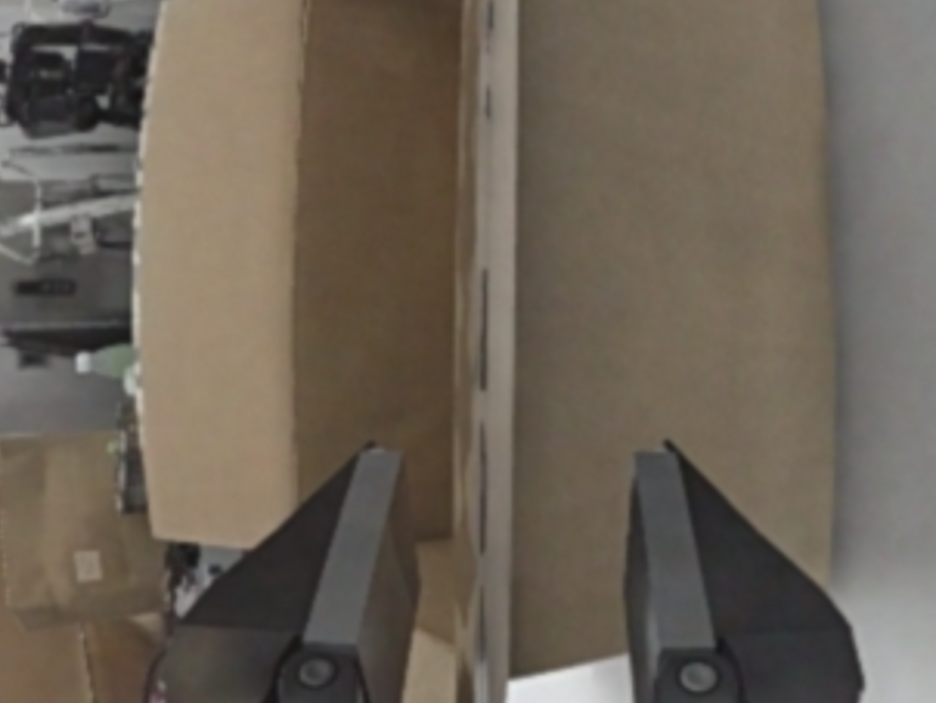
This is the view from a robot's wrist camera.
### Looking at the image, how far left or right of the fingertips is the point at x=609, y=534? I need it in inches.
right: 0.7 in

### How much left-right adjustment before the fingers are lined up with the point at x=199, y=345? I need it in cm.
left: 12.0 cm

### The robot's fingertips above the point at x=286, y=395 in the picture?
no

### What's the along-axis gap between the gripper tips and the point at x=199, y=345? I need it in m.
around 0.151 m

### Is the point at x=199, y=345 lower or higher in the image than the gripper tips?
higher

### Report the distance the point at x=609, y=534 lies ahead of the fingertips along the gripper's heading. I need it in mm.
around 35 mm

